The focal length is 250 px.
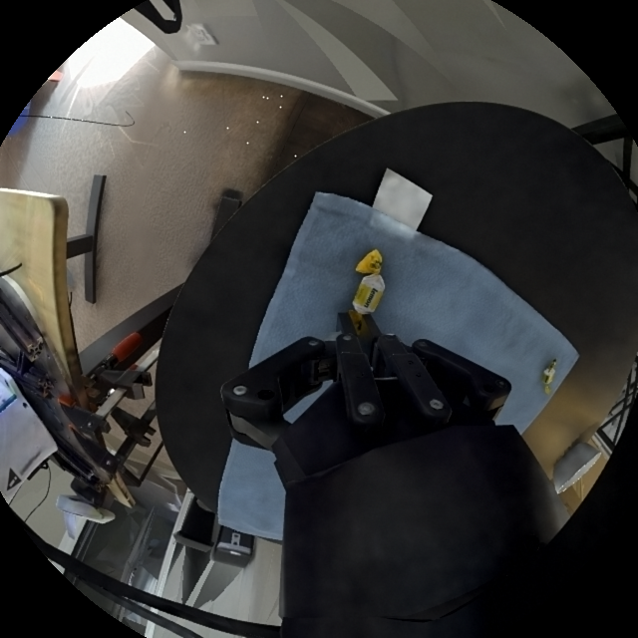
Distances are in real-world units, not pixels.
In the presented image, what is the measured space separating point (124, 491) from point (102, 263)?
108.8 centimetres

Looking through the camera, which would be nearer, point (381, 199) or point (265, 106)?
point (381, 199)

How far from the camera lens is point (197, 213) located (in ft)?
2.728

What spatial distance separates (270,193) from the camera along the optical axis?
155 mm

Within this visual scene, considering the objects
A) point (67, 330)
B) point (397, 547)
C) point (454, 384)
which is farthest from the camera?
point (67, 330)

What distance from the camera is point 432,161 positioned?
0.467ft

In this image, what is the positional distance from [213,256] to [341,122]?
0.848 meters

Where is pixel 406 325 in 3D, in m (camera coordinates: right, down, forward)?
(0.070, 0.005, 0.191)

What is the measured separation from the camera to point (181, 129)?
0.675 m

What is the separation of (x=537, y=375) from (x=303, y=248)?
313 millimetres

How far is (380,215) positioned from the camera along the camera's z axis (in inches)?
6.14

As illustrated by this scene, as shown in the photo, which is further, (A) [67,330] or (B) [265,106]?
(B) [265,106]

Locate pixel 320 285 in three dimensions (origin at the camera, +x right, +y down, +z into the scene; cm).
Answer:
(0.1, -2.4, 17.8)

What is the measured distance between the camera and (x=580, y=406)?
0.271 metres

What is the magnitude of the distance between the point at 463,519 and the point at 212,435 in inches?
11.63

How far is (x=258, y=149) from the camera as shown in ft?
2.412

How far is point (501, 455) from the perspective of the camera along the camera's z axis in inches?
1.34

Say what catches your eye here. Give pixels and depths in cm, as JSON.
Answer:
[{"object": "sweet", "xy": [371, 291], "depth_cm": 15.4}]
